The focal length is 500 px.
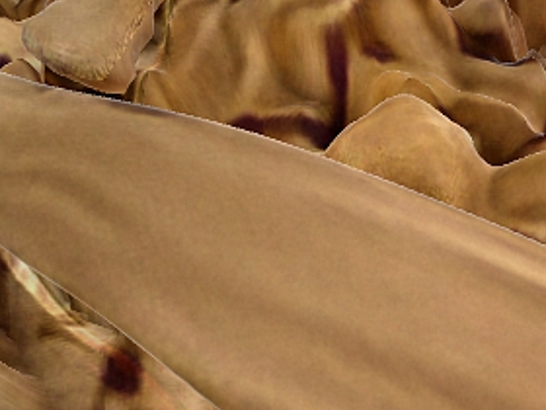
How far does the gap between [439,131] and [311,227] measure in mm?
46

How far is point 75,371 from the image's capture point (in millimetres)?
86

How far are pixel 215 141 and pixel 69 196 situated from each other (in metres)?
0.02

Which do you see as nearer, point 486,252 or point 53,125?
point 486,252

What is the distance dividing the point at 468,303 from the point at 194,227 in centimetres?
2.5

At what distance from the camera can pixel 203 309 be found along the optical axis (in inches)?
1.56

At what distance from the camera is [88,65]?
76 millimetres

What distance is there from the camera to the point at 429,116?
78 mm

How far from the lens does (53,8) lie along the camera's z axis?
79mm

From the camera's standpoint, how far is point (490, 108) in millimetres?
83

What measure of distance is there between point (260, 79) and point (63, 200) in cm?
5.9

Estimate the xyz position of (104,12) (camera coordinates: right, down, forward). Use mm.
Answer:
(-31, -33, 81)

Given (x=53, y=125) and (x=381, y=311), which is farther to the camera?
(x=53, y=125)

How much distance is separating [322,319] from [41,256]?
0.114ft

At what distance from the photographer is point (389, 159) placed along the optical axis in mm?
78

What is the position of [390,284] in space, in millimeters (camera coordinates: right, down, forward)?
(8, 6, 34)

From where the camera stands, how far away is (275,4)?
0.312 feet

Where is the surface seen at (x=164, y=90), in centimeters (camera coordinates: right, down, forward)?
(-2.1, -2.1, 9.1)

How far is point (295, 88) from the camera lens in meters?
0.11
